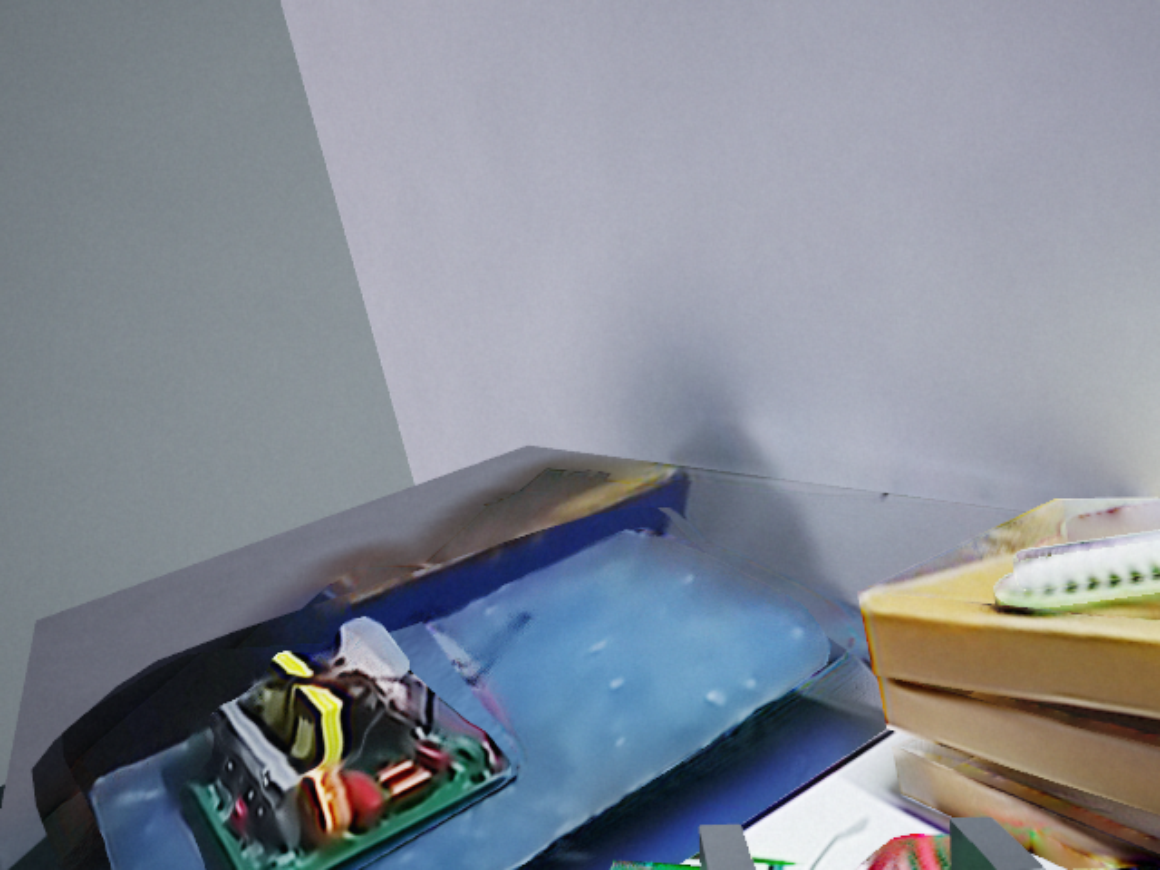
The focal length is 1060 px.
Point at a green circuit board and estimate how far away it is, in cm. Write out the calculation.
Position in the image: (336, 791)
Edges: (192, 832), (435, 694)
Span in the image = sqrt((435 - 192)^2 + (832 - 694)^2) = 279 px
True span ≈ 17.0 cm
Depth = focal length * true span / span in the image = 1060 * 17.0 / 279 = 64.6 cm
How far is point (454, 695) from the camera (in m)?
0.799
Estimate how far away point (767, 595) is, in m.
0.852
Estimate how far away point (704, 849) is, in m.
0.175
